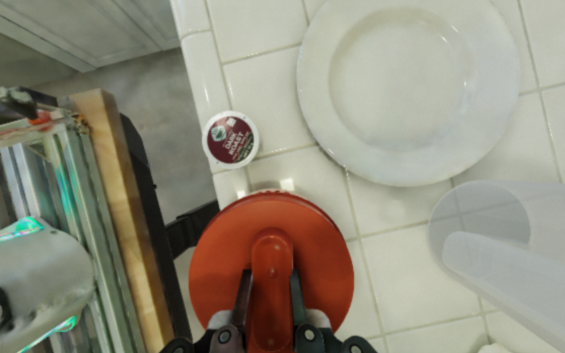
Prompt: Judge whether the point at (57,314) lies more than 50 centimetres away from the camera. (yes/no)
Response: no

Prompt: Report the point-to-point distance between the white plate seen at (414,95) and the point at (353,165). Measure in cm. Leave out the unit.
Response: 10.2

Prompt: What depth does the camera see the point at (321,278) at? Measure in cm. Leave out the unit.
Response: 13.8

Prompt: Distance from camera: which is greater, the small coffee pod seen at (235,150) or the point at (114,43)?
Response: point at (114,43)

